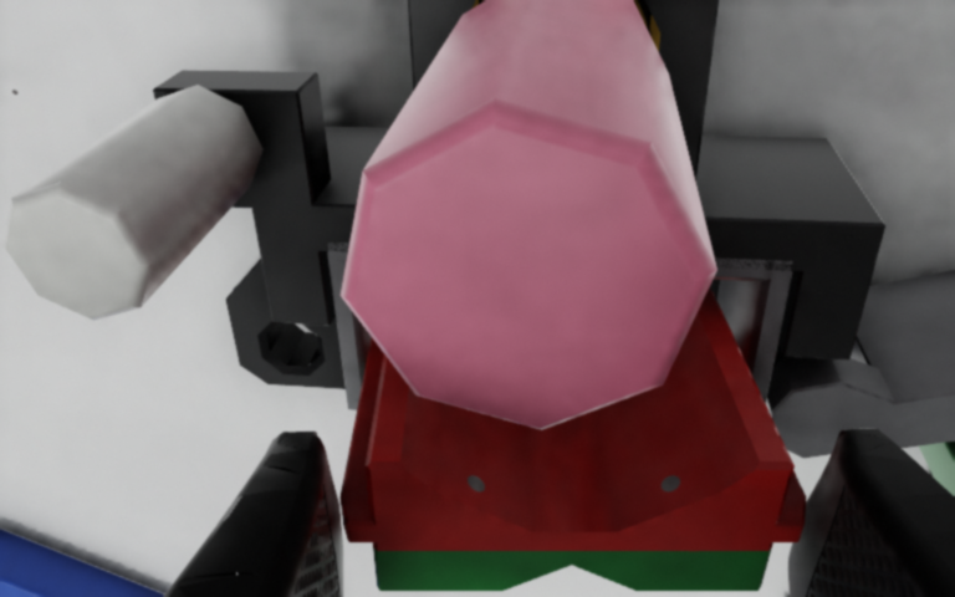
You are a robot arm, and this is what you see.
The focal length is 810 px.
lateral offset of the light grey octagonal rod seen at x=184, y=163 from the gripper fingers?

left 1.5 in

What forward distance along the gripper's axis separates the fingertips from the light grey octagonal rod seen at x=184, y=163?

0.4 in

